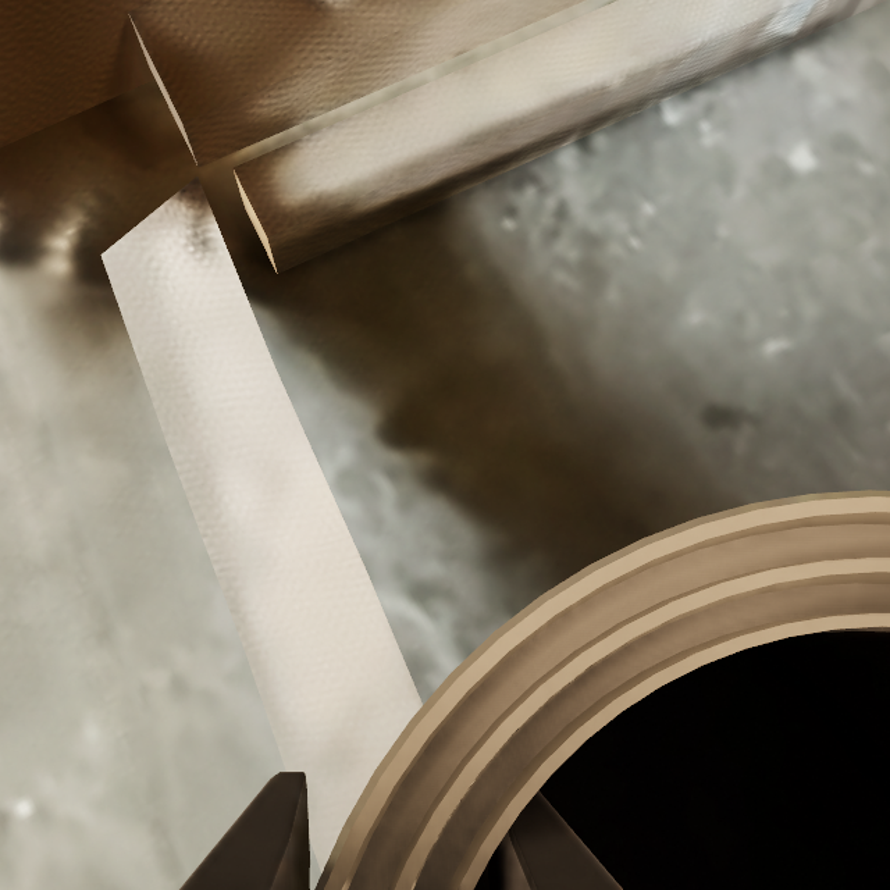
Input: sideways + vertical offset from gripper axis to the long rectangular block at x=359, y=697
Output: Left: 13 mm, down: 146 mm.
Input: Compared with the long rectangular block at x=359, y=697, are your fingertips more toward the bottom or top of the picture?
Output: Bottom.
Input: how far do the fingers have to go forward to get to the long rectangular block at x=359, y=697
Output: About 221 mm.
